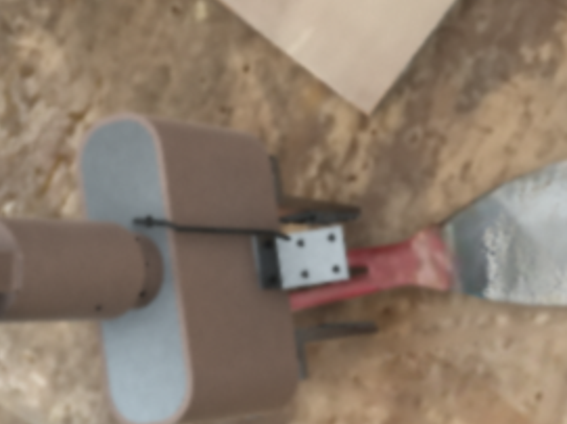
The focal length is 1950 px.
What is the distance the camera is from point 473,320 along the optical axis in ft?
3.559

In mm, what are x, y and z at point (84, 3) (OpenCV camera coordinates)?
(-118, -125, 1178)

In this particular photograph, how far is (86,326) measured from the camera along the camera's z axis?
3.813 feet

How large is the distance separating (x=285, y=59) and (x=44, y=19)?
156mm

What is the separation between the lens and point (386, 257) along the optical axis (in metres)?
1.089

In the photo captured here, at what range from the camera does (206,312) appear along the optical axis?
0.932m

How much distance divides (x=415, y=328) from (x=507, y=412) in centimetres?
7.1

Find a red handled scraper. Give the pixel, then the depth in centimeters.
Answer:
(538,255), 106.8 centimeters

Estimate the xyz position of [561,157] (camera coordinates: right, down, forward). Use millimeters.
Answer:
(154, -30, 1075)

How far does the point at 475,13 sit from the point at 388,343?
0.193m

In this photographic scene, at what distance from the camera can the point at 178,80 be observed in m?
1.155

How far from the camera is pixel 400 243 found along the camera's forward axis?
3.570 ft

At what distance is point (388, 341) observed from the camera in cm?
110.0

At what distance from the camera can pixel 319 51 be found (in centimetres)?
111.8
